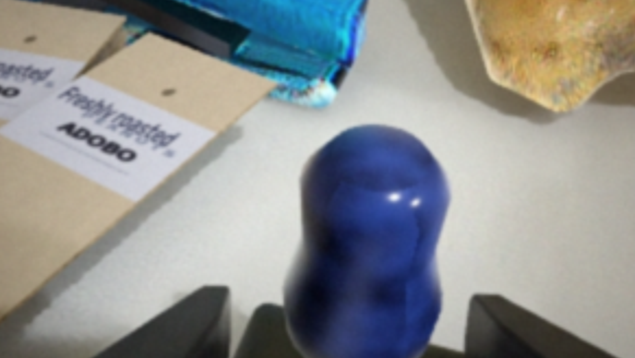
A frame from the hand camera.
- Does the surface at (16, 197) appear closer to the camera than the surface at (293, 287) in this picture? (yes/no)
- no
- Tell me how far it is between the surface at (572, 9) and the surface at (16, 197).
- approx. 16.0 cm
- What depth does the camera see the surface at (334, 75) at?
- approx. 23.6 cm
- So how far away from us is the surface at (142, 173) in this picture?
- approx. 16.8 cm
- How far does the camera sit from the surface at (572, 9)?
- approx. 21.2 cm
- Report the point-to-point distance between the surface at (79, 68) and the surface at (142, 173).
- approx. 5.3 cm
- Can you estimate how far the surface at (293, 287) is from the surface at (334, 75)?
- approx. 15.1 cm
